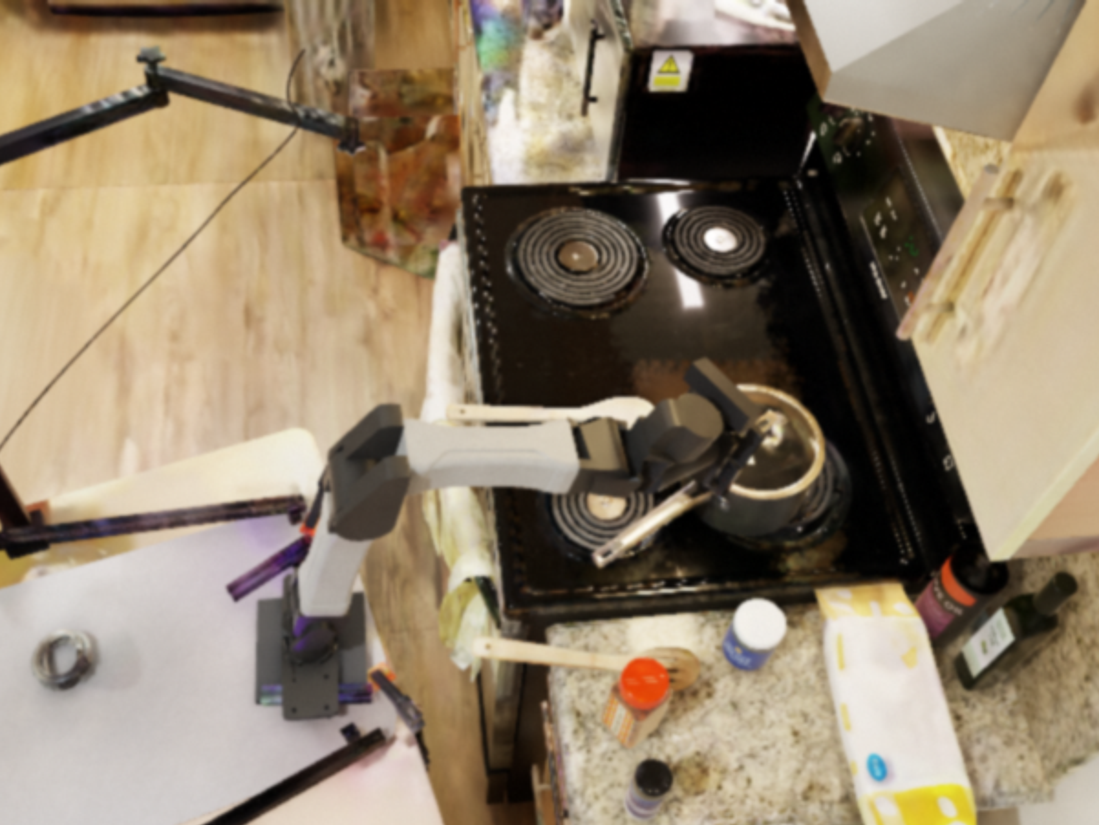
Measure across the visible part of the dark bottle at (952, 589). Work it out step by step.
Physical size: about 7.1 cm
Endpoints: (936, 575), (980, 614)
Size in pixels = sqrt((980 - 936)^2 + (614 - 575)^2) = 59 px
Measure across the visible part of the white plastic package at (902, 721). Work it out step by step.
Physical size: about 14.2 cm
Endpoints: (841, 738), (948, 710)
Size in pixels = sqrt((948 - 841)^2 + (738 - 710)^2) = 111 px
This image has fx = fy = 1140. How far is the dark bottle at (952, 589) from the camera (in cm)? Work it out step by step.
Depth = focal length * physical size / size in pixels = 1140 * 7.1 / 59 = 137.2 cm
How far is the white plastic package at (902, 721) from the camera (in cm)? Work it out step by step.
Depth = focal length * physical size / size in pixels = 1140 * 14.2 / 111 = 145.8 cm
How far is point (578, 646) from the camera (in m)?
1.501
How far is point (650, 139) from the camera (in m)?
1.912
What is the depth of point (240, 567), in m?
1.549
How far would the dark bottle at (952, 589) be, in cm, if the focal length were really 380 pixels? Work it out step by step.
Depth = focal length * physical size / size in pixels = 380 * 7.1 / 59 = 45.7 cm
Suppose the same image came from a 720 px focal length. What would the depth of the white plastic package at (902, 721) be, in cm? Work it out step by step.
Depth = focal length * physical size / size in pixels = 720 * 14.2 / 111 = 92.1 cm
